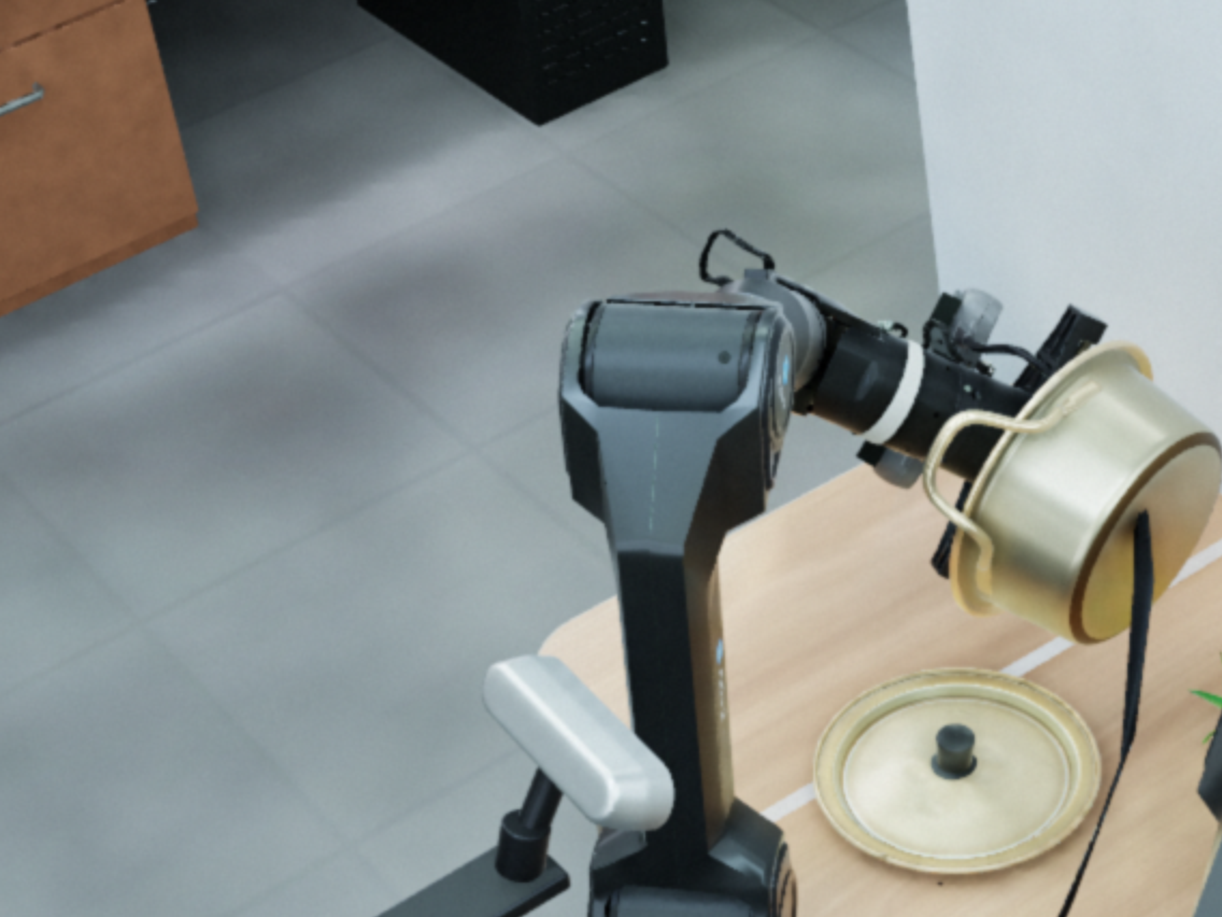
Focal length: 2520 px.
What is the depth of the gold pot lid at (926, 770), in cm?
147.7
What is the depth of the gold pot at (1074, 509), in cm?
129.4
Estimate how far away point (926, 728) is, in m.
1.513
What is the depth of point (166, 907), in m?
2.500
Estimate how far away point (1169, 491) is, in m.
1.299
